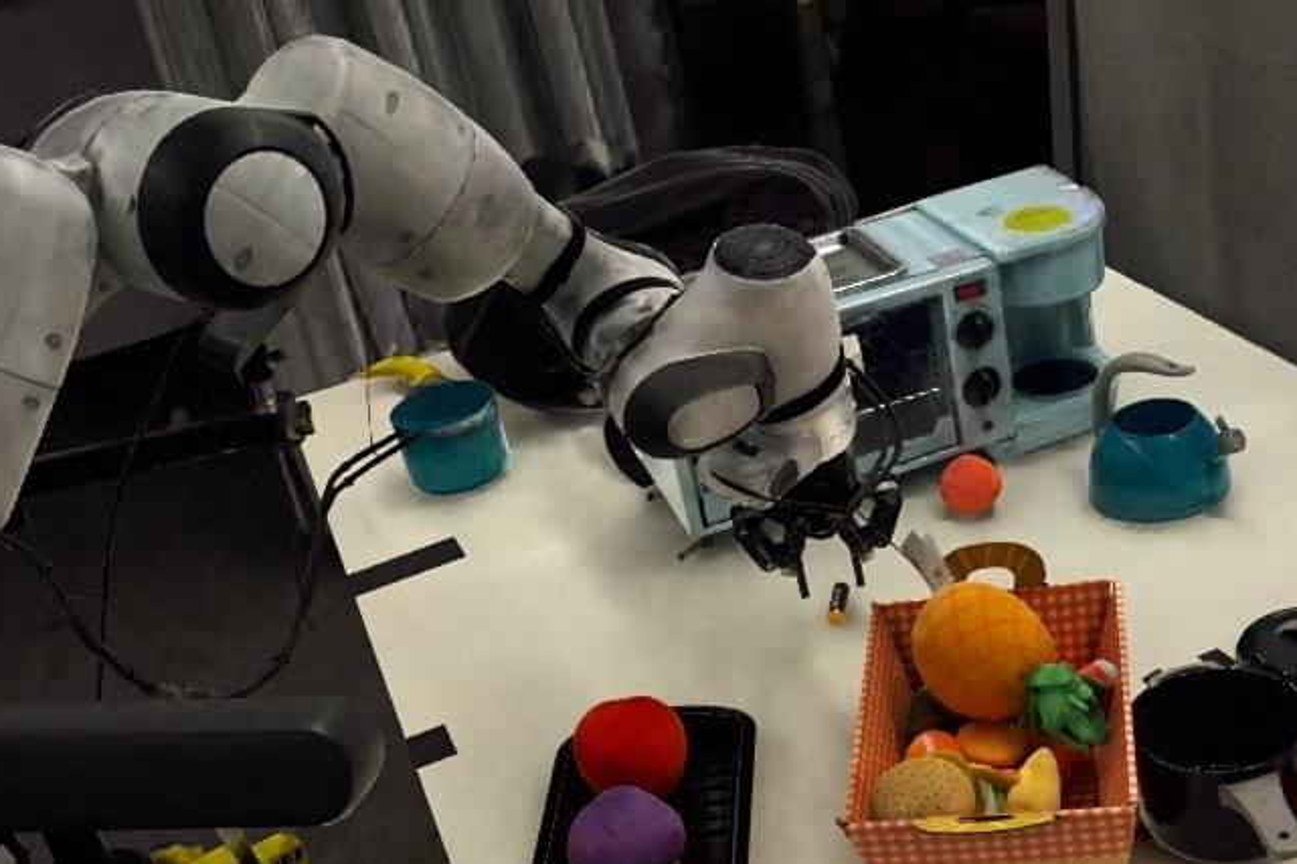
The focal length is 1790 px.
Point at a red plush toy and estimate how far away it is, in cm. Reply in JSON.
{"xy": [658, 755], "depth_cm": 127.3}
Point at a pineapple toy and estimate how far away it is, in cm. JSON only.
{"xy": [966, 652], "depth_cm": 118.7}
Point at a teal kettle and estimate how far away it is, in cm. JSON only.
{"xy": [1126, 476], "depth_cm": 151.7}
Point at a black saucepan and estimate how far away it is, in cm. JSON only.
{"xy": [1253, 792], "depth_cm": 108.7}
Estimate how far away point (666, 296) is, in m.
1.26
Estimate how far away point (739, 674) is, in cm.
145.0
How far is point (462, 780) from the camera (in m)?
1.40
